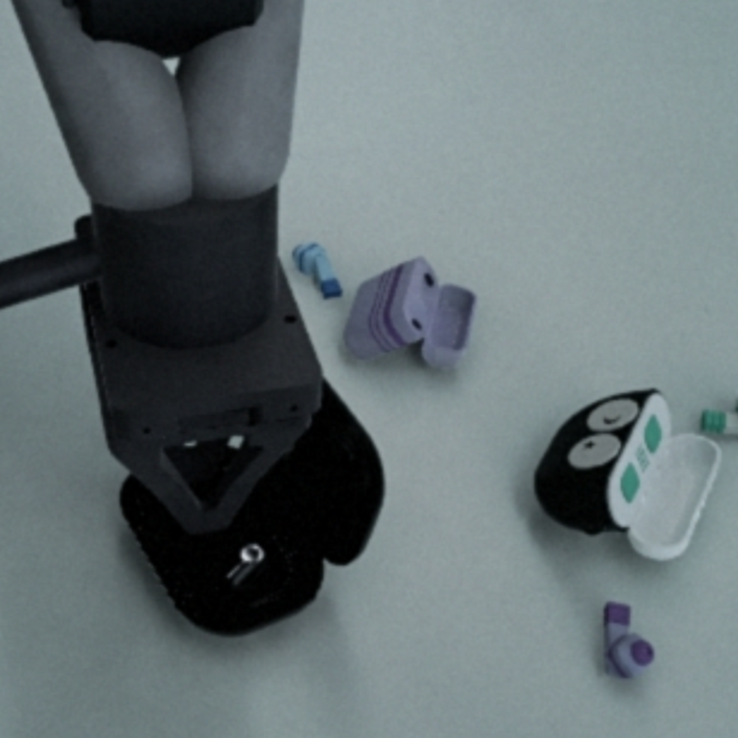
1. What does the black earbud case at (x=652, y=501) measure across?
about 6.3 cm
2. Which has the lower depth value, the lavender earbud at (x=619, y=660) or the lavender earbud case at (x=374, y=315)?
the lavender earbud
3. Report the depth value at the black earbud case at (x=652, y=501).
about 47.1 cm
